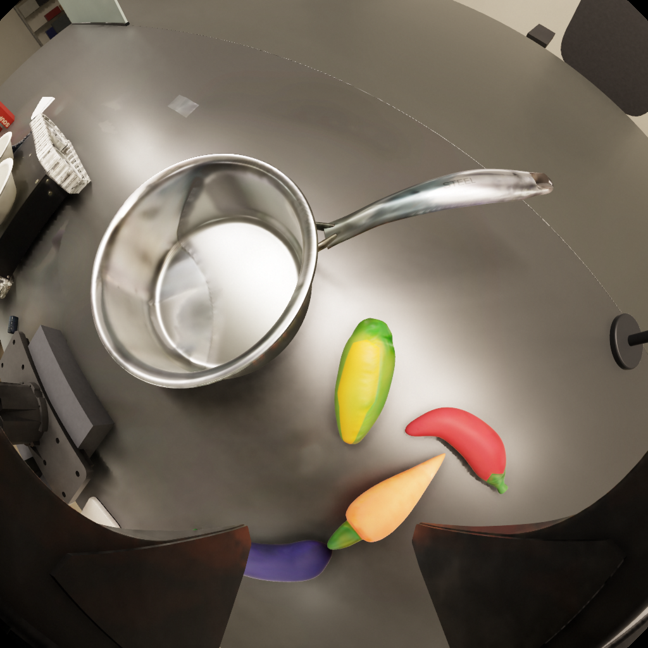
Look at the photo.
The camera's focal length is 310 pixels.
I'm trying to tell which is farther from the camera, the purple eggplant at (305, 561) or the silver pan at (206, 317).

the silver pan

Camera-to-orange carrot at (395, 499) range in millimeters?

199 millimetres

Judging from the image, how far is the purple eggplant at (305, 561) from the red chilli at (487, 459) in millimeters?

167 millimetres

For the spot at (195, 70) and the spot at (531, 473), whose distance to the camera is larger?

the spot at (195, 70)

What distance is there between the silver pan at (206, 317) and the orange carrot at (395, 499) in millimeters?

222 millimetres

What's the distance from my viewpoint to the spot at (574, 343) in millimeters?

251 millimetres

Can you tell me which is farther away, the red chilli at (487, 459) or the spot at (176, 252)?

the spot at (176, 252)

